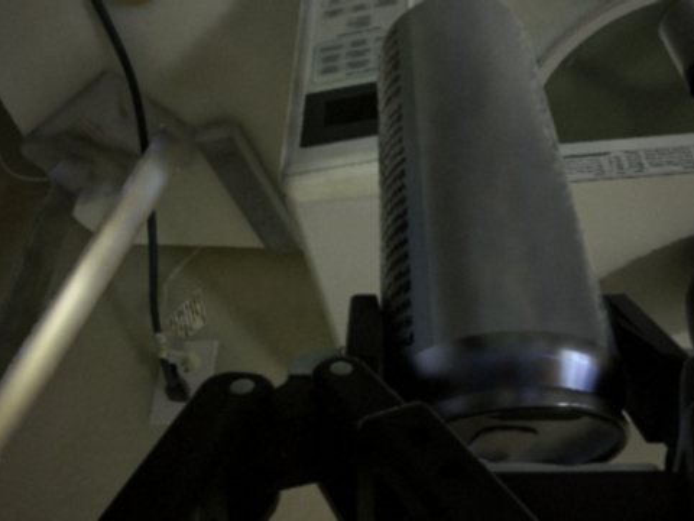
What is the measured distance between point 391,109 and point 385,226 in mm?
43

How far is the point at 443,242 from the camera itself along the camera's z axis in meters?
0.141

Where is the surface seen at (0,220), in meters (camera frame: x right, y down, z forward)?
(-0.548, -0.063, 1.004)

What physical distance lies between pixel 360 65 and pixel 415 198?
0.813 ft

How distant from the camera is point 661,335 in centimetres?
13.3

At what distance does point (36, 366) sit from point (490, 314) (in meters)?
0.497

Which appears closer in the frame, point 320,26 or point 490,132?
point 490,132

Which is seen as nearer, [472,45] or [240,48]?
[472,45]

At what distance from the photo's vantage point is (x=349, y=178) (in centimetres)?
33.4

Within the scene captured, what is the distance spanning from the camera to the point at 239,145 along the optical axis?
70.1 cm

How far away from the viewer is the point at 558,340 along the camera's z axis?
12.0 cm

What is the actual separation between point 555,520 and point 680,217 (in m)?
0.328

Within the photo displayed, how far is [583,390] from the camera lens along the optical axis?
11.9 cm

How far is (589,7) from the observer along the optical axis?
516mm

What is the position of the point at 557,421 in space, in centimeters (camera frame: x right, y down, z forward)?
(4.7, 3.6, 13.2)

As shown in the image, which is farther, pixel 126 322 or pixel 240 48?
pixel 126 322

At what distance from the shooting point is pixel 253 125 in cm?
70.6
